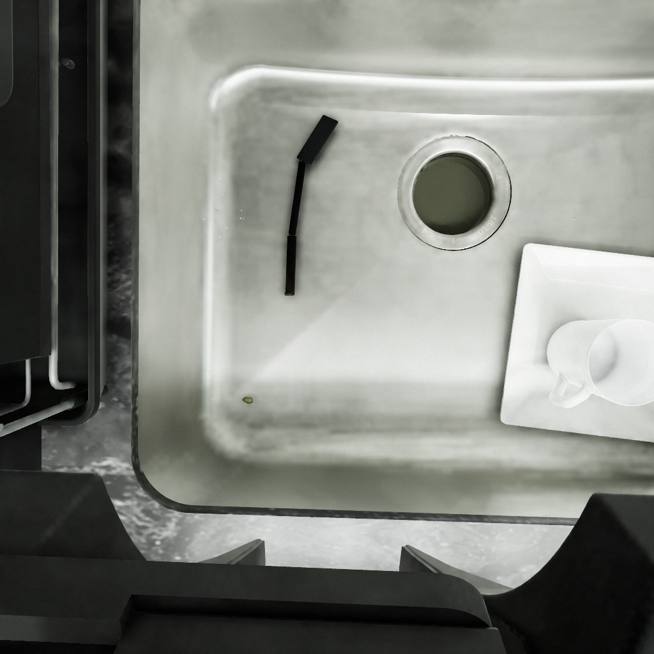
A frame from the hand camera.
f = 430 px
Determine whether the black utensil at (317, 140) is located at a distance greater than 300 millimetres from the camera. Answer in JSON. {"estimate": true}
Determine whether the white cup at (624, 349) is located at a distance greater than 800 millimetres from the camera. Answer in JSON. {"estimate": false}
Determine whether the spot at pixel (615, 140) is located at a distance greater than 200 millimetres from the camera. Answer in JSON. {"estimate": true}
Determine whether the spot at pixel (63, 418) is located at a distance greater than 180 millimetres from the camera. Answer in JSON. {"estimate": true}
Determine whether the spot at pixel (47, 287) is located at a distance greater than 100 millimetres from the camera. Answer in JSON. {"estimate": true}
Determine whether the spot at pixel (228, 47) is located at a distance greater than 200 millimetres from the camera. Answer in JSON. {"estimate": true}
